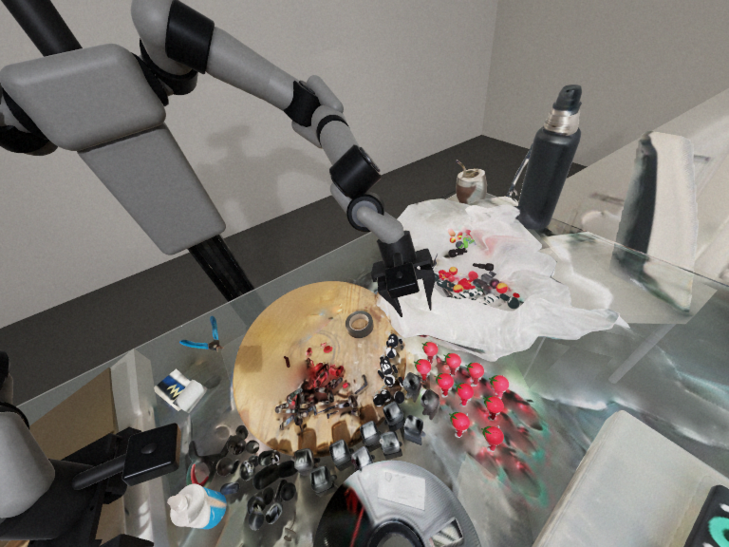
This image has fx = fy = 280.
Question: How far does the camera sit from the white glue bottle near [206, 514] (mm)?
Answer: approximately 399 mm

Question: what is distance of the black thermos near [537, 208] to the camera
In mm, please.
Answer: approximately 733 mm

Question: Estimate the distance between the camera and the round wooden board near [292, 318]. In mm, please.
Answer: approximately 671 mm

